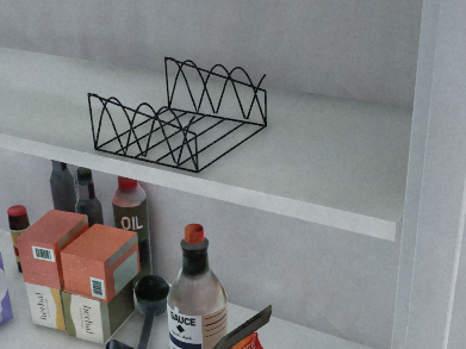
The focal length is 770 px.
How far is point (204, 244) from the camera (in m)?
1.065
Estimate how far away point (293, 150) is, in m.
0.874
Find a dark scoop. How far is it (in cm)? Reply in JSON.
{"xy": [153, 305], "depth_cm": 125.9}
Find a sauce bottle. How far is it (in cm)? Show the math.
Pixel: (192, 313)
Endpoints: (167, 300), (227, 300)
Size in pixels = 227 - 167 = 60 px
True size: about 8.6 cm
Depth = focal length * true size / size in pixels = 770 * 8.6 / 60 = 110.4 cm
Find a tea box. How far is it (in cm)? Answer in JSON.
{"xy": [86, 322], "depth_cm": 121.5}
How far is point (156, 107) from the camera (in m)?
1.029
